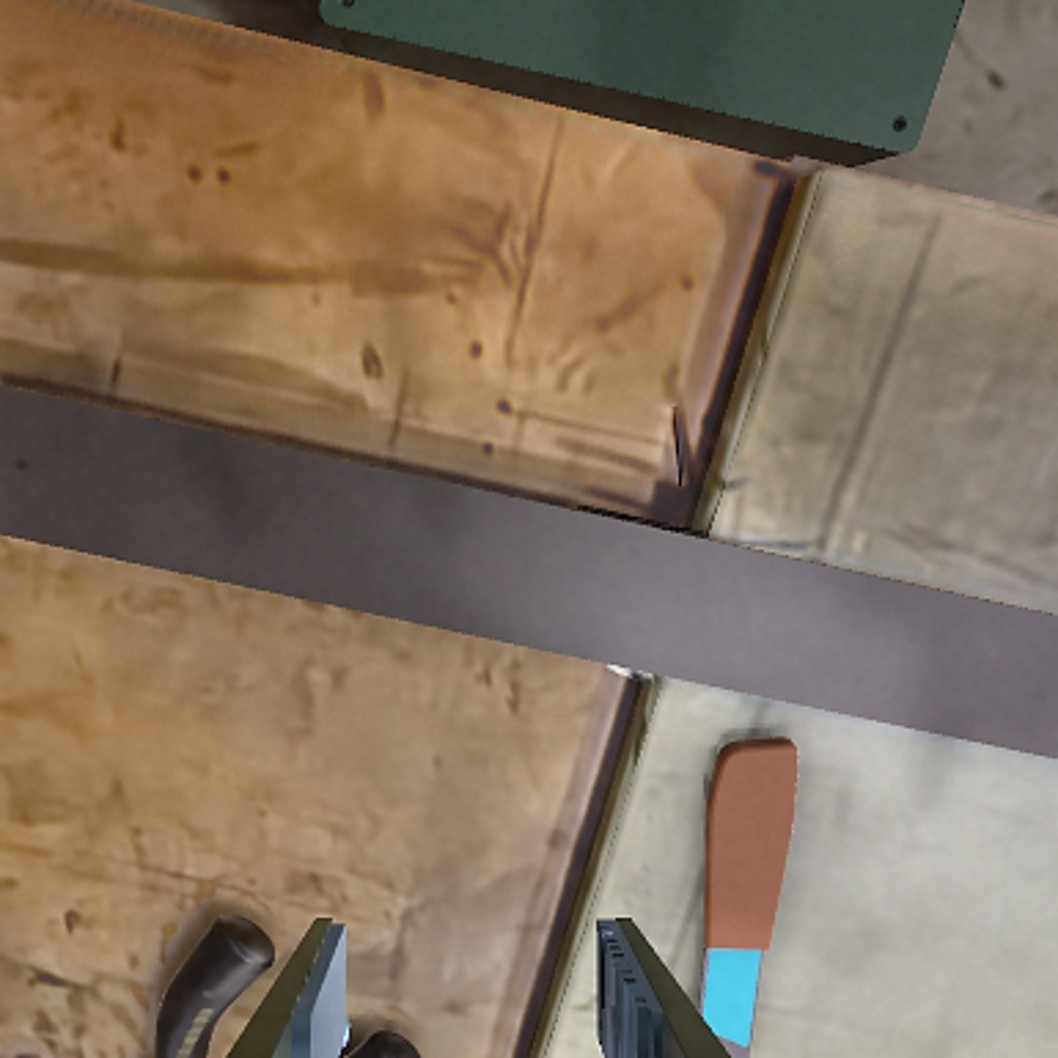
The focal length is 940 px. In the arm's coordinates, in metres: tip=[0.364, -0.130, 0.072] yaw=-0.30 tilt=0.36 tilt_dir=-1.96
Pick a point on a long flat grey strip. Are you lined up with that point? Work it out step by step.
Long flat grey strip: pixel (834, 663)
Spot straight below the gripper: (482, 671)
Gap right in the image ≈ 0.115 m
Gap up in the image ≈ 0.016 m
Image right, in the arm's axes = (cos(yaw), sin(yaw)) = (cos(-0.30), sin(-0.30)) = (0.955, -0.296)
Image up, in the arm's axes = (-sin(yaw), cos(yaw)) = (0.296, 0.955)
Move = gap right × image right + gap up × image up = 0.115 × (0.955, -0.296) + 0.016 × (0.296, 0.955) = (0.115, -0.019) m
New position = tip + move = (0.364, -0.130) + (0.115, -0.019) = (0.479, -0.149) m
Distance to move = √(0.115² + (-0.019)²) = 0.117 m
Lined up (within 0.02 m)? 0.117 ≥ 0.02, so no
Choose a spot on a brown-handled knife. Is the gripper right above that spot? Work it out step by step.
Brown-handled knife: pixel (765, 773)
Spot straight below the gripper: (482, 671)
Gap right in the image ≈ 0.094 m
Gap up in the image ≈ -0.021 m
Image right, in the arm's axes = (cos(yaw), sin(yaw)) = (cos(-0.30), sin(-0.30)) = (0.955, -0.296)
Image up, in the arm's axes = (-sin(yaw), cos(yaw)) = (0.296, 0.955)
Move = gap right × image right + gap up × image up = 0.094 × (0.955, -0.296) + (-0.021) × (0.296, 0.955) = (0.084, -0.048) m
New position = tip + move = (0.364, -0.130) + (0.084, -0.048) = (0.448, -0.178) m
Distance to move = √(0.084² + (-0.048)²) = 0.097 m
Lined up (within 0.02 m)? 0.097 ≥ 0.02, so no
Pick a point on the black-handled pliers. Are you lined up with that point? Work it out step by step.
Black-handled pliers: pixel (229, 943)
Spot straight below the gripper: (482, 671)
Gap right in the image ≈ -0.094 m
Gap up in the image ≈ -0.103 m
Image right, in the arm's axes = (cos(yaw), sin(yaw)) = (cos(-0.30), sin(-0.30)) = (0.955, -0.296)
Image up, in the arm's axes = (-sin(yaw), cos(yaw)) = (0.296, 0.955)
Move = gap right × image right + gap up × image up = -0.094 × (0.955, -0.296) + (-0.103) × (0.296, 0.955) = (-0.120, -0.071) m
New position = tip + move = (0.364, -0.130) + (-0.120, -0.071) = (0.244, -0.201) m
Distance to move = √((-0.120)² + (-0.071)²) = 0.139 m
Lined up (within 0.02 m)? 0.139 ≥ 0.02, so no
